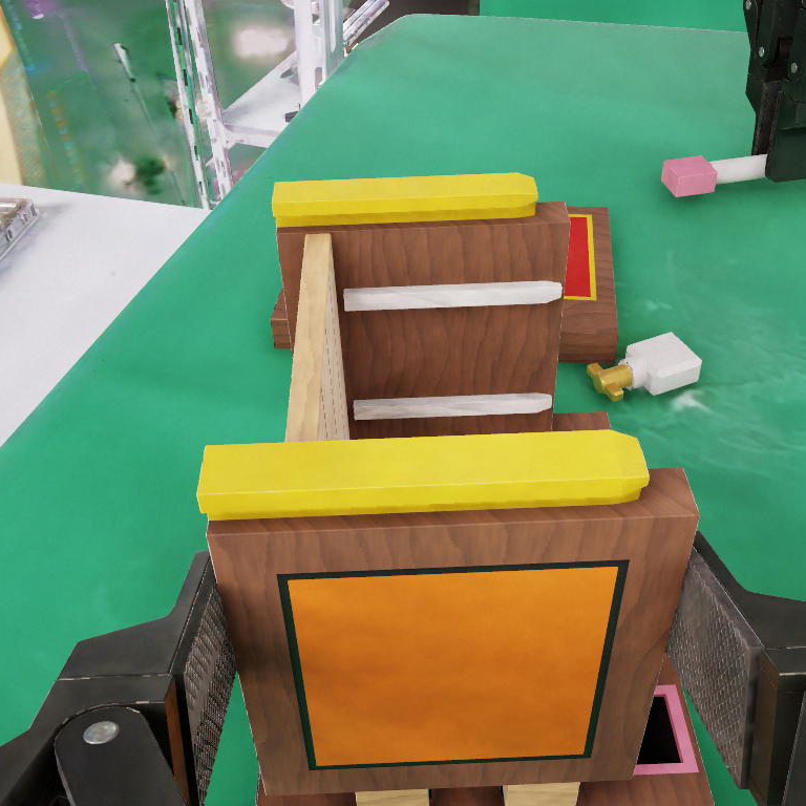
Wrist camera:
Tell me whether the jaws would still fall short of the toy at (692, 179) once pushed 50 cm along their axis. Return a boolean.
False

Tell me whether the jaws would still fall short of the white block at (657, 369) once pushed 30 cm along their axis. Return a boolean.
False

What vertical offset, in the gripper frame, lies between the toy at (692, 179) and the gripper's approach axis? Answer in a sentence.
The vertical component of the toy at (692, 179)'s offset from the gripper axis, in the wrist image, is 4.1 cm up.

Estimate how far the white block at (657, 369) sits to the left or right of the gripper tips. Answer in a sentence.
The sideways correction needed to align the end effector with the white block at (657, 369) is 8.1 cm right.

Which way should the end effector shift to line up with the toy at (692, 179), left or right? Answer in a sentence.
To reach the toy at (692, 179), the hand has to go right.

